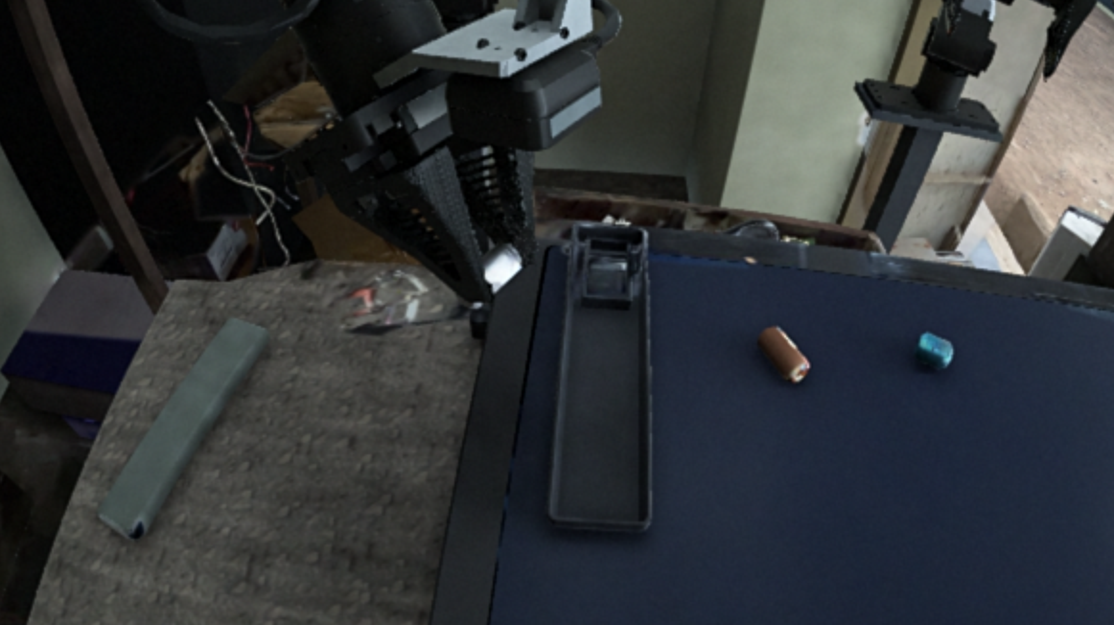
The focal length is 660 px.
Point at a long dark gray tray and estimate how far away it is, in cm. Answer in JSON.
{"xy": [608, 480], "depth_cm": 31.1}
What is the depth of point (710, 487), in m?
0.31
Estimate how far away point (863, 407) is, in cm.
34.8
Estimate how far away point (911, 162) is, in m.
0.83
